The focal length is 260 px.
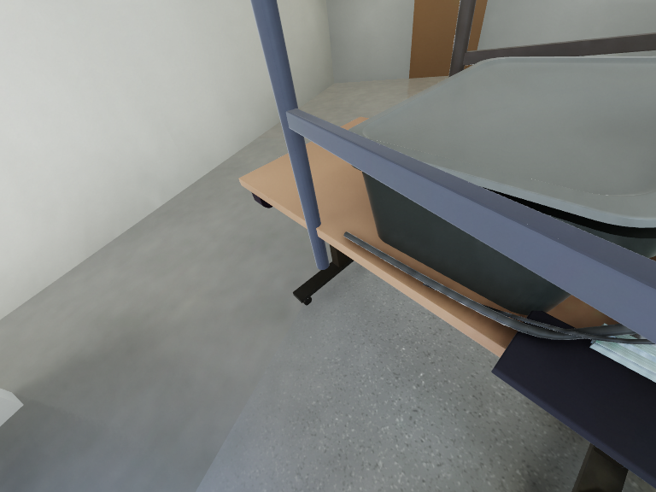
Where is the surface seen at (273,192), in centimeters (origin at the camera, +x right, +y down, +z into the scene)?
(-16.8, -16.4, 78.5)

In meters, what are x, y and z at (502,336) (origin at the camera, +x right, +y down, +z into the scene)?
(0.259, 0.134, 0.394)

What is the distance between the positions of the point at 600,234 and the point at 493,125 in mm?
238

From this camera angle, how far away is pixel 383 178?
0.926 feet

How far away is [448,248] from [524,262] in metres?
0.256

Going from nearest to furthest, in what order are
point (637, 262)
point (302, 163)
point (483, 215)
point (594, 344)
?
point (637, 262)
point (483, 215)
point (594, 344)
point (302, 163)

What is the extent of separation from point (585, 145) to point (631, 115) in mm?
118

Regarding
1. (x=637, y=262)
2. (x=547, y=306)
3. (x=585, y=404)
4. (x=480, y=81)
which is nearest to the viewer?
(x=637, y=262)

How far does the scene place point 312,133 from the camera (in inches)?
15.51

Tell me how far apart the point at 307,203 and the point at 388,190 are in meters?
0.204

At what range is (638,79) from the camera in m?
0.459

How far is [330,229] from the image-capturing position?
624 mm

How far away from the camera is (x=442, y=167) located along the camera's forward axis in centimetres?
33.0

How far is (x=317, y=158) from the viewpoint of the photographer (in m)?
0.911

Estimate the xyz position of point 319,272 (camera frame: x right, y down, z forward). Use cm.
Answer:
(-4.6, 14.1, 136.1)

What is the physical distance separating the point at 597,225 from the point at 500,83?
441 millimetres

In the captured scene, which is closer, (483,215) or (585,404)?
(483,215)

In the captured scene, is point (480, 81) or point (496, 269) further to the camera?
point (480, 81)

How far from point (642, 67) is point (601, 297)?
0.650 metres

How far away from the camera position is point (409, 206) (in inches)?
17.02

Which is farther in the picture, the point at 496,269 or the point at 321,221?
the point at 321,221

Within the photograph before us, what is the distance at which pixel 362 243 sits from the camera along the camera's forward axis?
551 mm

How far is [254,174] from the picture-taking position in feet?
2.920
